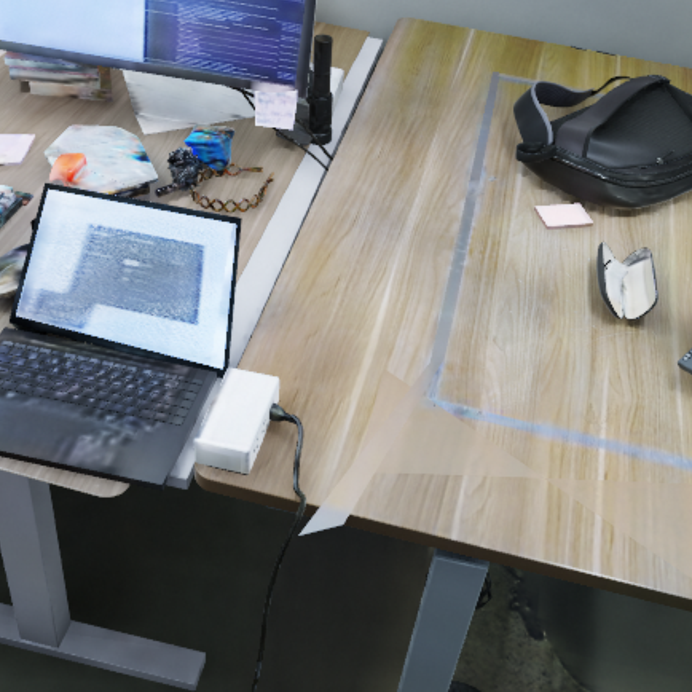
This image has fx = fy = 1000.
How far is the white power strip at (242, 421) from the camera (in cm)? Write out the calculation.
Physical size ≈ 7.8 cm
Edge pixels: (209, 408), (266, 431)
Size in pixels = √((266 - 209)² + (431 - 408)²) = 61 px
Depth = focal length × physical size / size in pixels = 1000 × 7.8 / 61 = 127.9 cm
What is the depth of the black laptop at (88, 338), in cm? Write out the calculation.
Physical size ≈ 39.4 cm
Edge pixels: (61, 468), (118, 196)
Size in pixels = √((118 - 61)² + (468 - 196)²) = 278 px
Depth = focal length × physical size / size in pixels = 1000 × 39.4 / 278 = 141.7 cm
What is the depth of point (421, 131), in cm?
195.8
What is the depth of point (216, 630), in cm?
204.7
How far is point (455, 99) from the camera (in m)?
2.07
